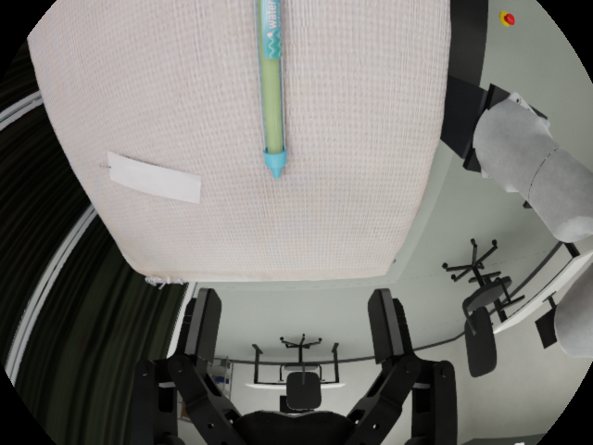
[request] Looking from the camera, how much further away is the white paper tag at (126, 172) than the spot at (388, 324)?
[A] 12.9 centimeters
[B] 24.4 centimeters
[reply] B
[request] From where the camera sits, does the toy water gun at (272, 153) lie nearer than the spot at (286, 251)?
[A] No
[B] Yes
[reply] B
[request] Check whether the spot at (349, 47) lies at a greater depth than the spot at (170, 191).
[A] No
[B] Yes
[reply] A
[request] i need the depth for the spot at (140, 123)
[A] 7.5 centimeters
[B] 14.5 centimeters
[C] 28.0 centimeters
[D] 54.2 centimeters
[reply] C
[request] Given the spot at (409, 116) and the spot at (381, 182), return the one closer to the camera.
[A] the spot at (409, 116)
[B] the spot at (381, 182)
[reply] A
